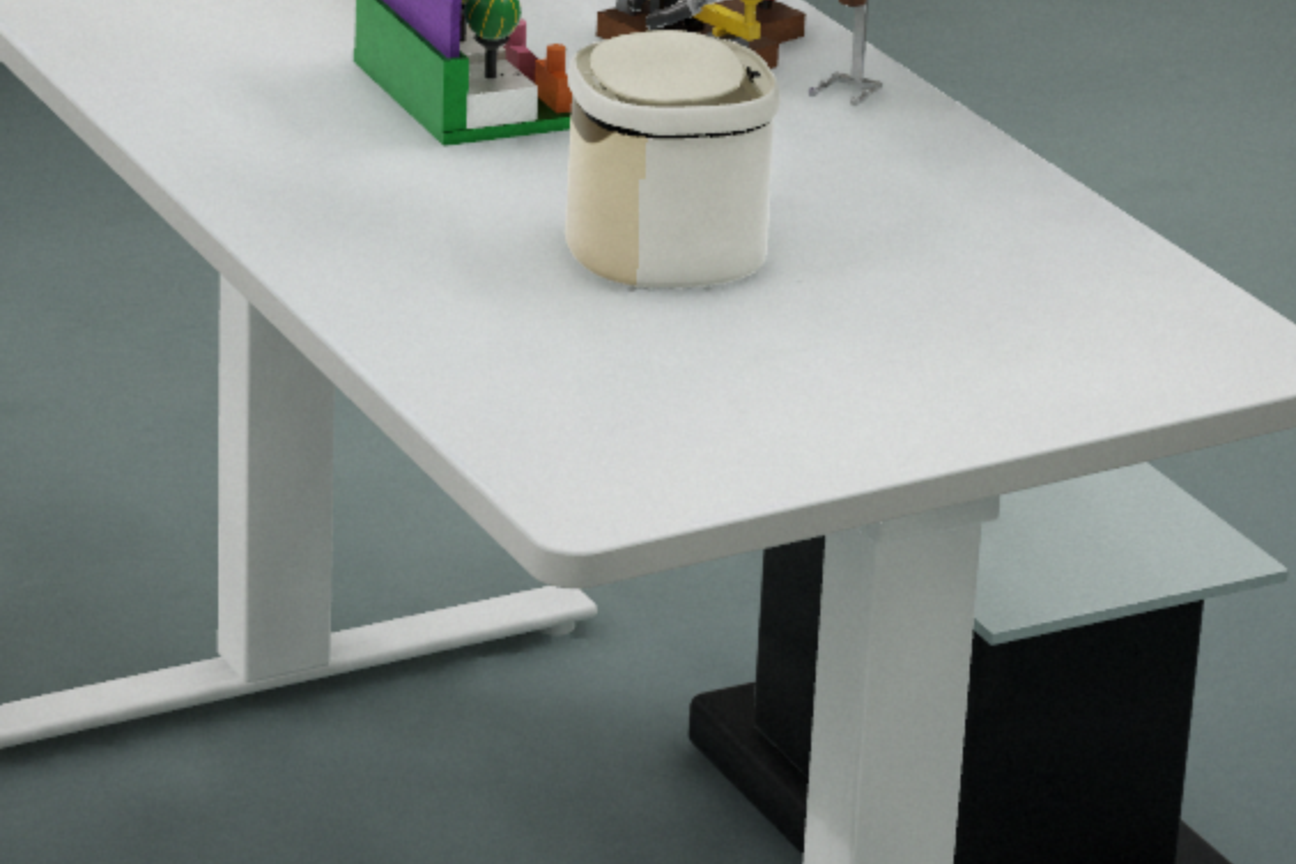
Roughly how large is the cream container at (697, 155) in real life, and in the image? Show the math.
Actual span: about 17.7 cm
Opposite edges: (671, 286), (675, 29)
Span in pixels = sqrt((675 - 671)^2 + (286 - 29)^2) = 257 px
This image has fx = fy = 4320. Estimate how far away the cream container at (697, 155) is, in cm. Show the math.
Distance = focal length * actual span / span in pixels = 4320 * 17.7 / 257 = 297.5 cm
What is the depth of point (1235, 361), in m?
2.732
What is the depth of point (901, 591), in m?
2.674
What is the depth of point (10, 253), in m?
4.485
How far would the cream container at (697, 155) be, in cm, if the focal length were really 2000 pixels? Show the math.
Distance = focal length * actual span / span in pixels = 2000 * 17.7 / 257 = 137.7 cm
